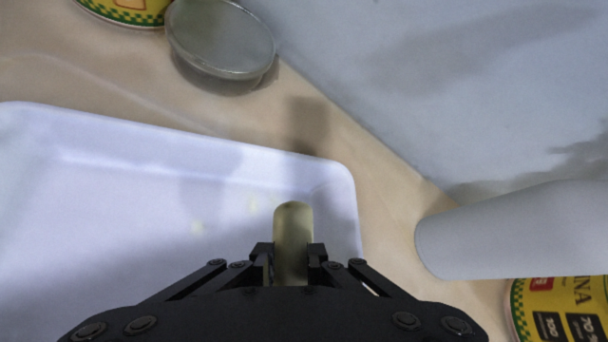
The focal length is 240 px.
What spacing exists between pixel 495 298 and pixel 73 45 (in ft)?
1.572

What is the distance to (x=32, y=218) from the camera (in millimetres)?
141

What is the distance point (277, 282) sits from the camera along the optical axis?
111mm

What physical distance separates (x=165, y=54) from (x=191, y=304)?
0.244 meters

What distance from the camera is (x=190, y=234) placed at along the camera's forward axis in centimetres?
17.1

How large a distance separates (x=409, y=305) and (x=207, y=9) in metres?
0.276

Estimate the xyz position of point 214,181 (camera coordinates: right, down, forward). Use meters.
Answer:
(-0.073, 0.009, 0.192)

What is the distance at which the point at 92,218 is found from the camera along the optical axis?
15.2cm

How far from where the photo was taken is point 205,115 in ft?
0.714

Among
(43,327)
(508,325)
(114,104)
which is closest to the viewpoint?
(43,327)

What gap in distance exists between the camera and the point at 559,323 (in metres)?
0.218

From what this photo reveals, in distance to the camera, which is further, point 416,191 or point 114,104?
point 416,191

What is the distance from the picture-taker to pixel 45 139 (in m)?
0.151

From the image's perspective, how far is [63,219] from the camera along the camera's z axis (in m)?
0.146

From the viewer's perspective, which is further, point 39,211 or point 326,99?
point 326,99

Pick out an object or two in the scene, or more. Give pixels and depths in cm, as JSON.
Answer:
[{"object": "white spray bottle", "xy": [561, 223], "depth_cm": 15.2}]

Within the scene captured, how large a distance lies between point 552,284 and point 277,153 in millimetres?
303

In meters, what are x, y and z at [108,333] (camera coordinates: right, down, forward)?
(-0.042, 0.035, 0.051)
